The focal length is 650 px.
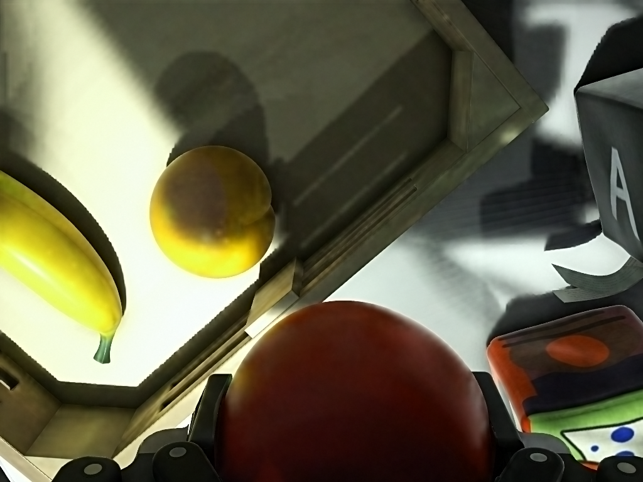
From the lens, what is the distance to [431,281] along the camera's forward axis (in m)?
0.349

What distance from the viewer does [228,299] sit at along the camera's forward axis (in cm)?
34.8

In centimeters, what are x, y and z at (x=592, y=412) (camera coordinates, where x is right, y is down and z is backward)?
(11.7, 7.4, -28.1)

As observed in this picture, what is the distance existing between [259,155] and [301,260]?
2.32 inches

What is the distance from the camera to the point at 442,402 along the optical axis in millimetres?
152

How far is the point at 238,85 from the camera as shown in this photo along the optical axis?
1.037 feet

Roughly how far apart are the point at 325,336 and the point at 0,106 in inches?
9.51

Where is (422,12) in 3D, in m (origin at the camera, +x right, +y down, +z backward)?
(0.046, -0.105, -0.300)

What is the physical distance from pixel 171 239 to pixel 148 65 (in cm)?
9.0

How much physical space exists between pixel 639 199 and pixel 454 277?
0.103m

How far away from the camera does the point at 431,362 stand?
160mm

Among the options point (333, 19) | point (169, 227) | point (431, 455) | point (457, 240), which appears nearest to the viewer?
point (431, 455)

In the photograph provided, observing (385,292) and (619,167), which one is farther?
(385,292)

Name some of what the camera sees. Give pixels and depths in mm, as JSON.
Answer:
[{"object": "yellow banana", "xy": [78, 285], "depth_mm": 313}, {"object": "small round fruit", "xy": [191, 201], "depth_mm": 279}]

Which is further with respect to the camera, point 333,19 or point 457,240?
point 457,240

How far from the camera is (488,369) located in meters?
0.364

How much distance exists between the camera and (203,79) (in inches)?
12.42

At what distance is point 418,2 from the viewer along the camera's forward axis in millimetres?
291
